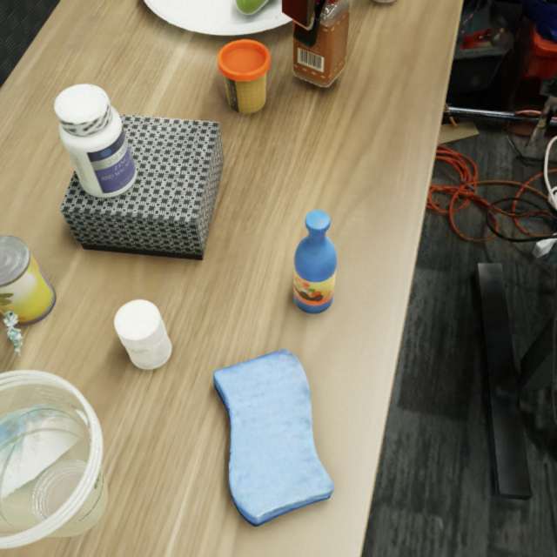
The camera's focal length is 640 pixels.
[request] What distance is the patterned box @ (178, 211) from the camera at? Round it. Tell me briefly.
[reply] Roughly 51cm from the viewpoint.
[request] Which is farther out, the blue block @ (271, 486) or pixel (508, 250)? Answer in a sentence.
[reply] Pixel (508, 250) is more distant.
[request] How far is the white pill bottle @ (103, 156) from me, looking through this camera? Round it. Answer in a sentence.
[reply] It's about 48cm away.
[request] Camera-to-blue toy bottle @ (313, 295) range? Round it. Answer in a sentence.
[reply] The camera is 50cm from the blue toy bottle @ (313, 295).
